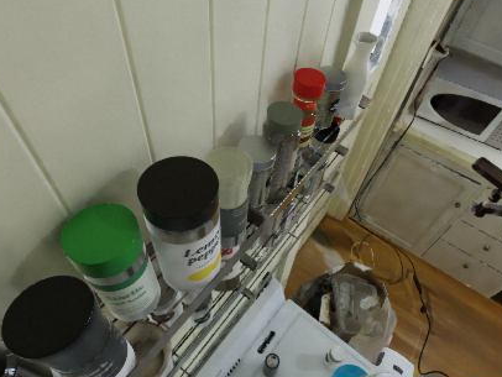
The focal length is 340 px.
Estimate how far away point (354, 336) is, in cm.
116.1
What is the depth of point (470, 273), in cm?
215.5
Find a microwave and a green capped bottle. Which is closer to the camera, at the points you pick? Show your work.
Microwave: at (459, 100), depth ≈ 168.1 cm
Green capped bottle: at (104, 234), depth ≈ 25.5 cm
Comparison: 25.5 < 168.1
Closer to the camera: green capped bottle
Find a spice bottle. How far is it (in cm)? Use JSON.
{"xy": [285, 131], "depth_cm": 39.0}
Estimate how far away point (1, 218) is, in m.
0.218
